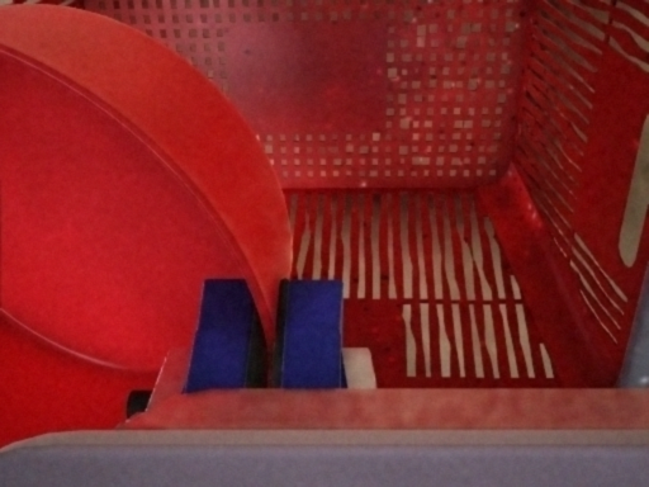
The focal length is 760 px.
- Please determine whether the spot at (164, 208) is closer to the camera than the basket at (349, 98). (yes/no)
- Yes.
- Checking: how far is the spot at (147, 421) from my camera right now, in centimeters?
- 6.3cm.
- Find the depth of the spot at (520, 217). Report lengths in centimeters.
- 38.0cm.
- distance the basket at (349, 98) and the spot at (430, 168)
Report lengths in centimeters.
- 5.8cm.
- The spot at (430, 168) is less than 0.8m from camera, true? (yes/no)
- Yes.
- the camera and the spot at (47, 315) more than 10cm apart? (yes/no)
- Yes.
